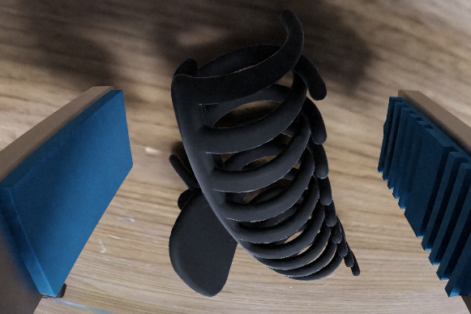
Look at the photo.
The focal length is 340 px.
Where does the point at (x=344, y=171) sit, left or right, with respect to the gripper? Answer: right
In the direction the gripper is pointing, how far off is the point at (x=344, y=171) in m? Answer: 0.035 m
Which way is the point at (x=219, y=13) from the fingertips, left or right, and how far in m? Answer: left: 0.009 m
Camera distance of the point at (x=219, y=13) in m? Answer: 0.084 m
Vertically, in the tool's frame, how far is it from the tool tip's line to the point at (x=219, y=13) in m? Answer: up: 0.027 m
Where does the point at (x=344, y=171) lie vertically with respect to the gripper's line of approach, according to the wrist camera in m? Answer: down: 0.032 m
